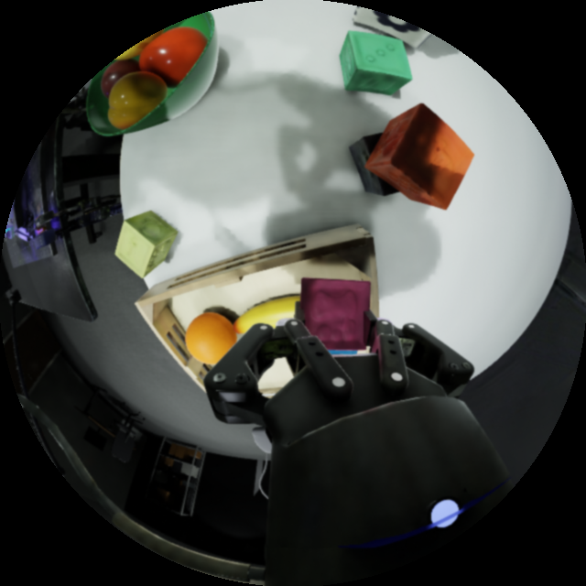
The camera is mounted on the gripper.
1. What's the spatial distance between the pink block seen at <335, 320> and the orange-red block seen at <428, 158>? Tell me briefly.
My estimate is 13.2cm.
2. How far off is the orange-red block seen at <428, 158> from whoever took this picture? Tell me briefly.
I'd say 8.6cm.
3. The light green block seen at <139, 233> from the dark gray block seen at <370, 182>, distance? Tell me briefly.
Roughly 24.5cm in a straight line.
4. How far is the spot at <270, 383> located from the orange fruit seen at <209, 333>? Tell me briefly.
Close to 19.5cm.
